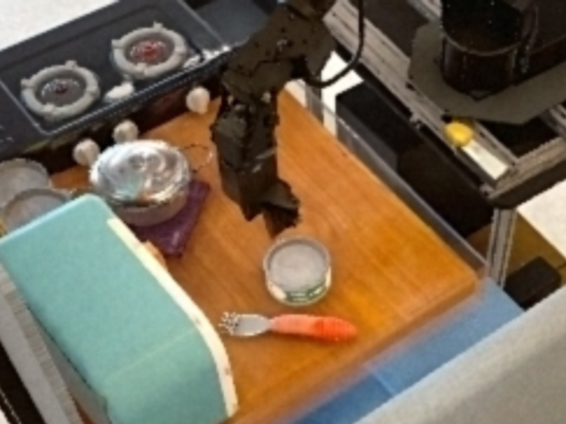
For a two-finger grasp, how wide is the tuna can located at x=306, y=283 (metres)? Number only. 0.066
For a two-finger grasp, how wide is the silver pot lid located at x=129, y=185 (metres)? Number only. 0.095
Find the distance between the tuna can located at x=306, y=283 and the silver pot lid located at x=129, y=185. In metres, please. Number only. 0.209
